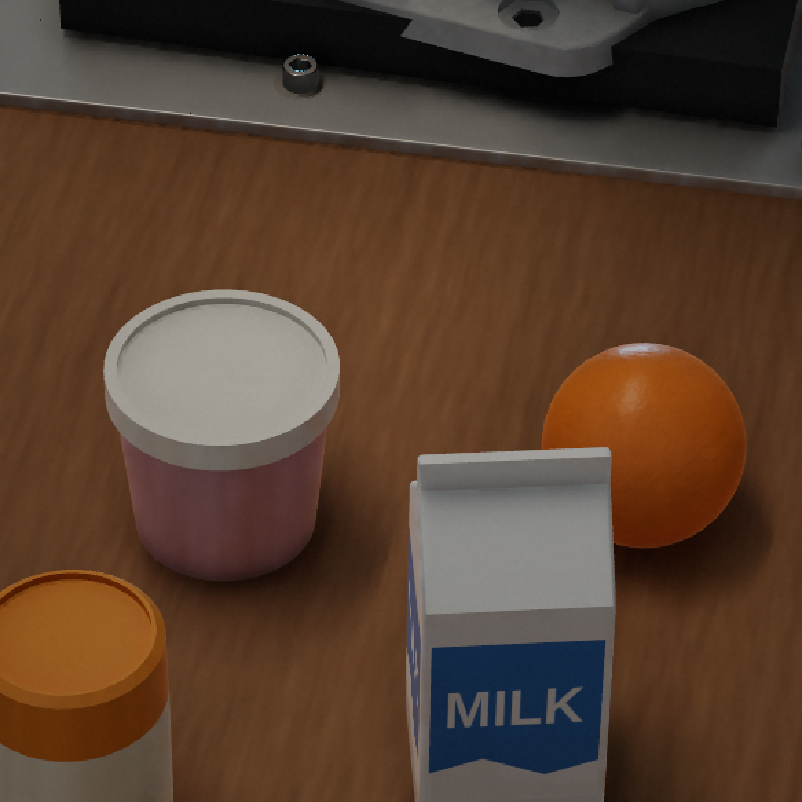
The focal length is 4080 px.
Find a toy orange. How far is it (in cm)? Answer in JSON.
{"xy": [681, 403], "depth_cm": 97.3}
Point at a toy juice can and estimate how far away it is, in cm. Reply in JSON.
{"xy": [32, 647], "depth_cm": 87.4}
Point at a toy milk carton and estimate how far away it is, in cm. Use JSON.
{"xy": [480, 678], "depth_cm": 89.2}
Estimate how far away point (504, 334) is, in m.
1.059
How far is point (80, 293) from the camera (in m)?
1.065
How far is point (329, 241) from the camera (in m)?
1.085
